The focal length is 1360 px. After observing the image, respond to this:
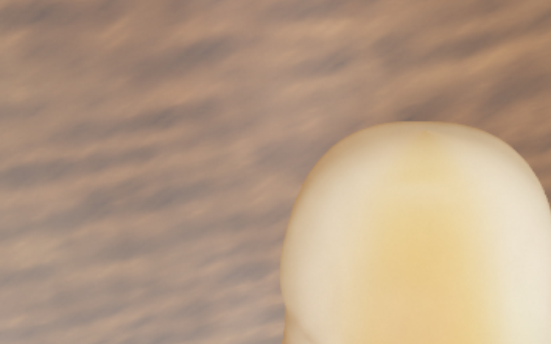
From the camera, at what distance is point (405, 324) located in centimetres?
13.9

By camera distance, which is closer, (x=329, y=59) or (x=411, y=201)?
(x=411, y=201)

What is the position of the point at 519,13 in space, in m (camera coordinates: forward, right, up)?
(0.193, 0.035, 0.023)

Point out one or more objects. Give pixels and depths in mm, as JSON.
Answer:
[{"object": "baguette", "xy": [436, 218], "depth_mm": 138}]

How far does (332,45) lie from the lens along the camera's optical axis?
197 millimetres

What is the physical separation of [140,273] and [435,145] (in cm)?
8.6

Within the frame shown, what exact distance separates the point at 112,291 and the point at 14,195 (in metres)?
0.021

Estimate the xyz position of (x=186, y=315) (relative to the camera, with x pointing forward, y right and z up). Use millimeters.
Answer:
(218, -14, -23)

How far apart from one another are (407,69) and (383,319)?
66mm

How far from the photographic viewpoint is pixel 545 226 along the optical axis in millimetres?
142

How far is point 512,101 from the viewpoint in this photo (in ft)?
0.651

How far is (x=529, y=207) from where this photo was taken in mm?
140

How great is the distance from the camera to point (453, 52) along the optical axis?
0.196 metres

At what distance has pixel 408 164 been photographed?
5.46 inches

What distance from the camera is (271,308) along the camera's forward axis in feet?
0.708

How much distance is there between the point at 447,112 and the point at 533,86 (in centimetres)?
1.3
